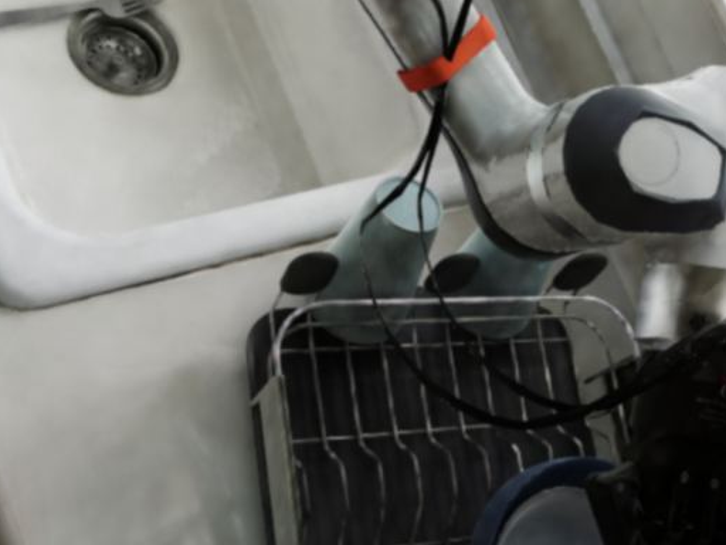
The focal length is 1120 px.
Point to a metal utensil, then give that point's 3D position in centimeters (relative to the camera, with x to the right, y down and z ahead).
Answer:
[31, 14], at (-33.4, -26.1, 119.0)

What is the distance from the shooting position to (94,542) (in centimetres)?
84.6

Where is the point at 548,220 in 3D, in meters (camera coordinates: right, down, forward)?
(0.113, -0.032, 0.674)

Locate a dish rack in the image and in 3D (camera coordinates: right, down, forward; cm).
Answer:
(284, 486), at (-5.5, 15.1, 79.9)

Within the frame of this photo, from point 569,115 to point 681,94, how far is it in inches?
2.96

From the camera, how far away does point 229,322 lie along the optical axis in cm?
94.4

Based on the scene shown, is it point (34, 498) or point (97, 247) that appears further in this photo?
point (97, 247)

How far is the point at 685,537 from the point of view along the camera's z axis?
0.671 metres

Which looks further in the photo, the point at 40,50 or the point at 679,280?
the point at 40,50

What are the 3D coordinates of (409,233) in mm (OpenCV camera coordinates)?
(34, -29, 829)

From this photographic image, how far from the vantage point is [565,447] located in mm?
981

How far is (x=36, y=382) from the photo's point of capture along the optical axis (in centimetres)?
87.5

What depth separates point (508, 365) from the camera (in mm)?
993

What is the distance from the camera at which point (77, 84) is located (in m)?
1.189

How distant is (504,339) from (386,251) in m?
0.207

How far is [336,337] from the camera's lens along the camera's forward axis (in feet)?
3.106

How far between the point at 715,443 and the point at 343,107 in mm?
625

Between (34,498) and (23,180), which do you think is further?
(23,180)

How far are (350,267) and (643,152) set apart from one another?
0.991ft
